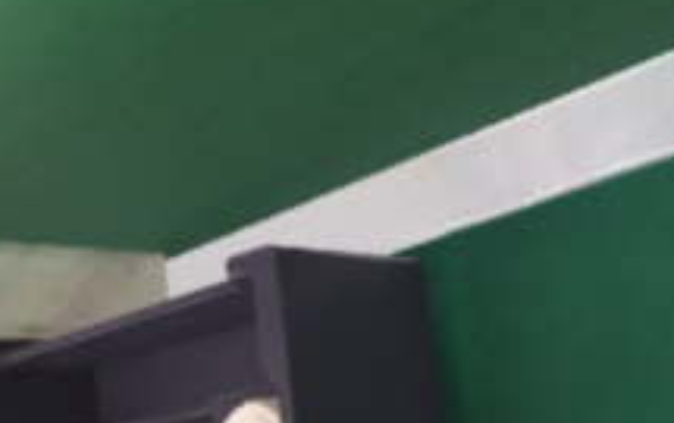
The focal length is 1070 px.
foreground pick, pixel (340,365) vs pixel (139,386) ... pixel (340,365)
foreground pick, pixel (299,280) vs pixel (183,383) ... pixel (299,280)
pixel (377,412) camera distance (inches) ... 15
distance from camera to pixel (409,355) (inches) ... 16
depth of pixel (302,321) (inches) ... 15
